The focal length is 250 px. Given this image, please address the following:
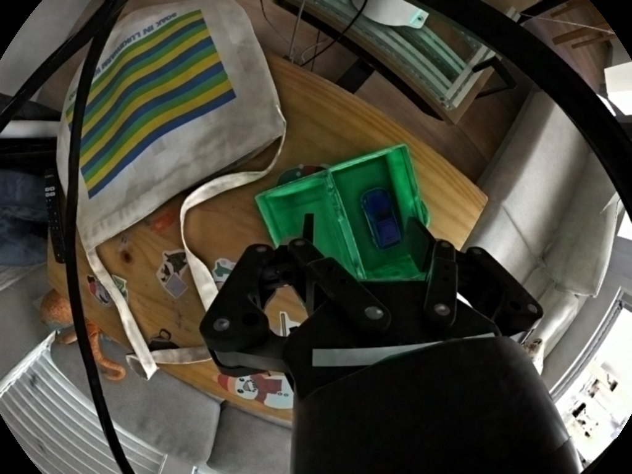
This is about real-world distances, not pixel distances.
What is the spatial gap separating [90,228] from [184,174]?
0.564 feet

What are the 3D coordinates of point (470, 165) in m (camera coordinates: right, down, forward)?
(0.893, -0.416, 1.211)

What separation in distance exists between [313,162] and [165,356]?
1.212 ft

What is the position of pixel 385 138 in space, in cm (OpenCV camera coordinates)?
(7.8, -11.1, 25.8)

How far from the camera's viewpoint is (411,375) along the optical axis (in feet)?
0.127

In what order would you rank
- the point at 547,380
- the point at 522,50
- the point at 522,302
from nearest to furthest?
the point at 522,50
the point at 522,302
the point at 547,380

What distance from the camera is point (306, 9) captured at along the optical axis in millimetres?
384

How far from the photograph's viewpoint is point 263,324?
0.077 m

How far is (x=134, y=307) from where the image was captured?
0.989ft

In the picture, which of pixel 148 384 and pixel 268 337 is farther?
pixel 148 384

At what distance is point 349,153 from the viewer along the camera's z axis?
26.1cm

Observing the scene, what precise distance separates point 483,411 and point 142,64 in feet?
1.271

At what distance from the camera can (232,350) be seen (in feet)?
0.244

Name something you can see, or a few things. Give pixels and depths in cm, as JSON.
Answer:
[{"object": "printed tote bag", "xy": [161, 63], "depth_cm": 21.2}, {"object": "blue toy car", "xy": [381, 210], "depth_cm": 25.9}, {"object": "black remote", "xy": [51, 183], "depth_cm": 22.6}]

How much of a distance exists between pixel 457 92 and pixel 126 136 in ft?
1.941

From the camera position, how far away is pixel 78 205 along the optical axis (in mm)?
240

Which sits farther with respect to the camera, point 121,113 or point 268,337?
point 121,113

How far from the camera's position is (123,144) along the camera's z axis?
230 millimetres
